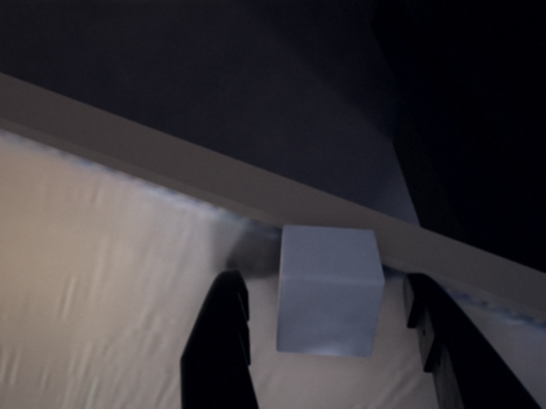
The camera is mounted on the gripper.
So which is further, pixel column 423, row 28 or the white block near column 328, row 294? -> pixel column 423, row 28
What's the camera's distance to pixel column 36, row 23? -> 854 millimetres
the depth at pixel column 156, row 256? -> 132 millimetres
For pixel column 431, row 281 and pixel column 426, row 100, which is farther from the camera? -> pixel column 426, row 100
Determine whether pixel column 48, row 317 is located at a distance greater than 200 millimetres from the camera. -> no
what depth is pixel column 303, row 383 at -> 150 millimetres
